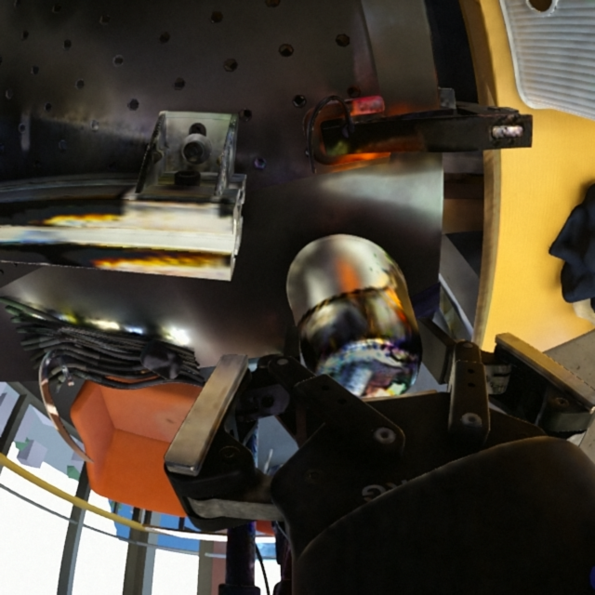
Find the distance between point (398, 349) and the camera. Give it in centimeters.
About 13.1 centimeters
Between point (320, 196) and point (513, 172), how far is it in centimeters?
About 23.5 centimeters
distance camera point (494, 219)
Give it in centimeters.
About 29.2 centimeters
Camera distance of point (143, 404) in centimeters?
About 107.6 centimeters
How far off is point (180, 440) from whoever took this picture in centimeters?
About 7.1 centimeters
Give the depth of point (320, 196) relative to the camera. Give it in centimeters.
About 16.3 centimeters
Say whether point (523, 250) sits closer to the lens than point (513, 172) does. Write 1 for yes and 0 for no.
0
